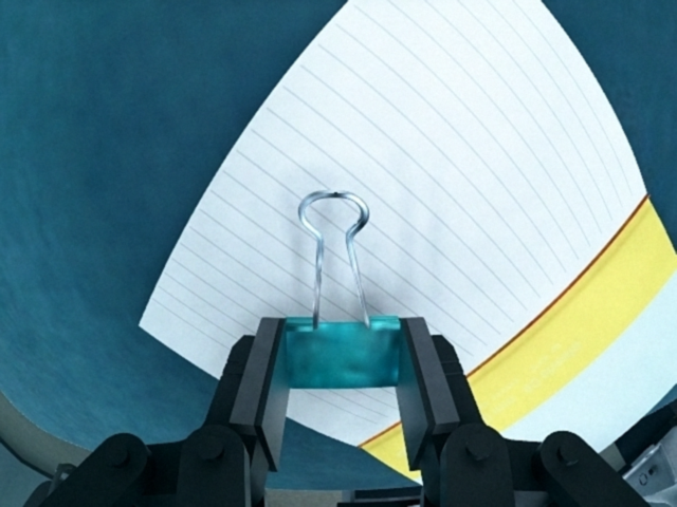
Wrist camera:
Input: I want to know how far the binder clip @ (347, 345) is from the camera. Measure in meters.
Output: roughly 0.08 meters
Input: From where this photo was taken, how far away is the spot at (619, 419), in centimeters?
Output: roughly 13 centimeters
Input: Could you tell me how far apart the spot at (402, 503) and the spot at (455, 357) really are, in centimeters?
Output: roughly 26 centimeters
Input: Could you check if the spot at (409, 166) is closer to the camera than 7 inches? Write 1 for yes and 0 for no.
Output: 1
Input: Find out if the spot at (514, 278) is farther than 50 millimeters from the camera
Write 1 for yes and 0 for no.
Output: 1
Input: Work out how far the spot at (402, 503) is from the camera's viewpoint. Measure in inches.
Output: roughly 9 inches
